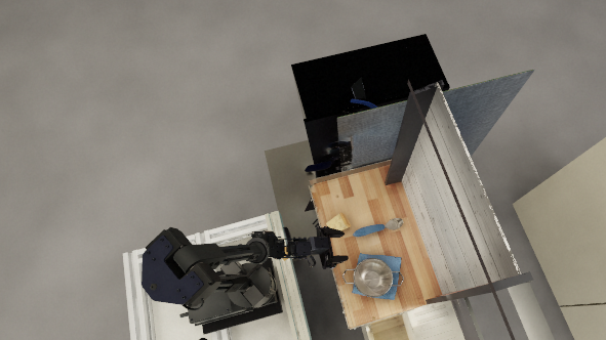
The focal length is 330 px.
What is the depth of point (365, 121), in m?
0.74
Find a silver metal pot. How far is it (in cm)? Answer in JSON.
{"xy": [371, 274], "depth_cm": 82.5}
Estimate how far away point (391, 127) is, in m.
0.79
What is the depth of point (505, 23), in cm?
172.6
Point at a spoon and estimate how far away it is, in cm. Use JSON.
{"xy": [397, 222], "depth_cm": 86.8}
